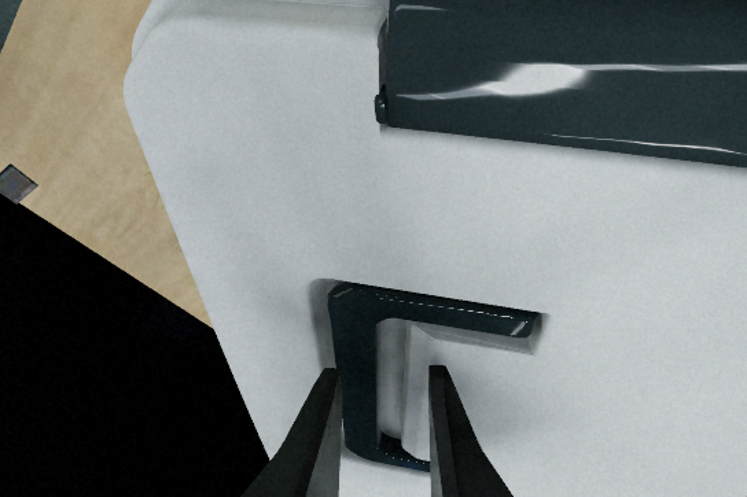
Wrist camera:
The straight-line distance between the gripper tips and pixel (x=486, y=445) is 5 cm.
Relative to where the jaws point in the wrist view, pixel (x=512, y=457) is 4 cm down.
Compared with the fingertips, pixel (x=512, y=457) sits off to the side by 4 cm to the right.
